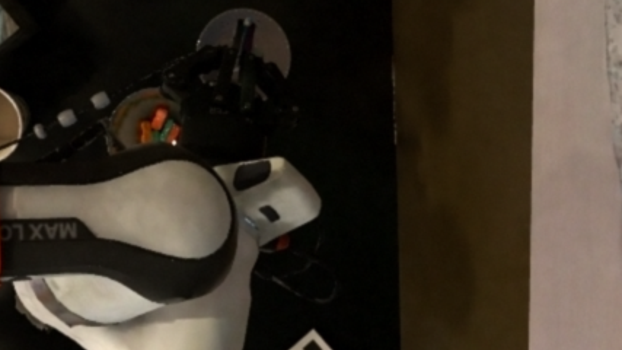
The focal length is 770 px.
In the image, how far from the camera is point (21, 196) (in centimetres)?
39.7

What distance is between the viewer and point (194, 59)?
0.675 m

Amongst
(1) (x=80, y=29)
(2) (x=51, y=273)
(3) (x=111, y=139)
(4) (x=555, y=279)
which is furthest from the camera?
(1) (x=80, y=29)

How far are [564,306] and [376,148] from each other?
570 mm

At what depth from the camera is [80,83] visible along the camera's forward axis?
0.943 m

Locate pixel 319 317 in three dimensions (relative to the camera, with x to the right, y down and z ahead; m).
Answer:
(0.011, 0.193, 1.037)

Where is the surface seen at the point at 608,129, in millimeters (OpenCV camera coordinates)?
(150, -23, 394)

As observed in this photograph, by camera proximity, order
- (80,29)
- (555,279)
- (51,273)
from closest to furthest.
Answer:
(51,273) < (555,279) < (80,29)

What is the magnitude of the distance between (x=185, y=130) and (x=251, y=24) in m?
0.134

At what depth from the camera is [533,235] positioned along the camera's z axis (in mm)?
491

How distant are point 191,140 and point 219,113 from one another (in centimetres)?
4.7

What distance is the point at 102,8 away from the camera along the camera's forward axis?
0.932 m

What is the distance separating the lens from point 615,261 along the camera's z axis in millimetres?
394

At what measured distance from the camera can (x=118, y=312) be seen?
48.2 cm

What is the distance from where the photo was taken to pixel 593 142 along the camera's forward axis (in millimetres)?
410

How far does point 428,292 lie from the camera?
2.961 ft

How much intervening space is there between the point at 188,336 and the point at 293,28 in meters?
0.538

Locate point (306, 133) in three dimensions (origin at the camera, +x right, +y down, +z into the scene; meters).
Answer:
(-0.006, -0.053, 0.993)

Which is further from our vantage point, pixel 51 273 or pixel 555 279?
pixel 555 279

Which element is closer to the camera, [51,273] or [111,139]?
[51,273]

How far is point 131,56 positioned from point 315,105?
23.9 cm

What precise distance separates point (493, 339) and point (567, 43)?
1.147 feet
